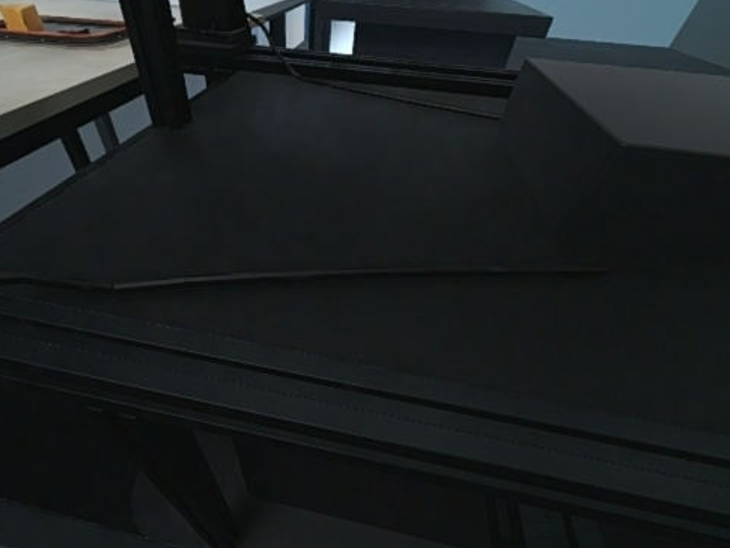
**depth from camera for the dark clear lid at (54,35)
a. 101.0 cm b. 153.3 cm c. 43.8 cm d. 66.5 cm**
c

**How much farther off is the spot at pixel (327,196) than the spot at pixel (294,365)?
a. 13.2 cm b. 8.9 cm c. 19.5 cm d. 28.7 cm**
a

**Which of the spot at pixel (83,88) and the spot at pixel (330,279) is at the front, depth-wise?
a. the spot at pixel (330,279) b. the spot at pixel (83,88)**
a

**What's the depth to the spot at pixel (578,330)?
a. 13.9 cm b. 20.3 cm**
b

